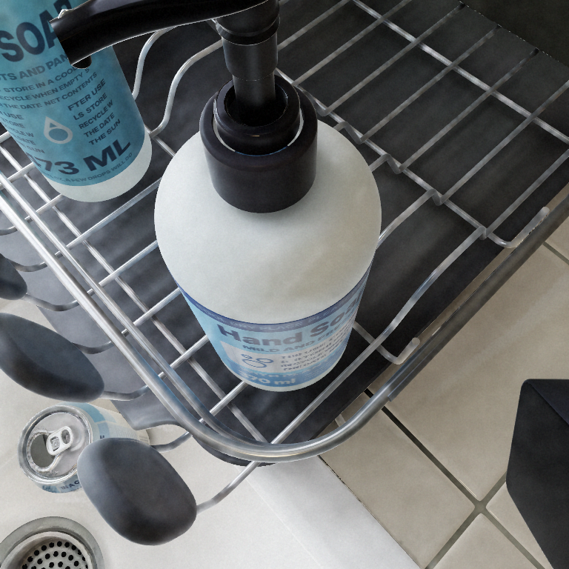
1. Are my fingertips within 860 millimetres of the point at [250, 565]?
yep
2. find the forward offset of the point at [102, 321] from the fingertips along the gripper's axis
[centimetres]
8.3 centimetres
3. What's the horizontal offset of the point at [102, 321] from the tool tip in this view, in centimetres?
6.0 centimetres to the left
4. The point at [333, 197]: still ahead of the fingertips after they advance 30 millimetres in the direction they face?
yep
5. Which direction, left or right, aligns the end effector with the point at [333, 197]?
right
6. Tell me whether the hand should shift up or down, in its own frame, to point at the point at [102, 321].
down
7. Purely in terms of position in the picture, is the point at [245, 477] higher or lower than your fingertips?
lower
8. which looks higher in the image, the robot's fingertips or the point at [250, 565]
the robot's fingertips
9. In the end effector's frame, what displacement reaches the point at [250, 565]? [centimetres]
2.3 centimetres to the left, 31.2 centimetres down, 24.5 centimetres forward
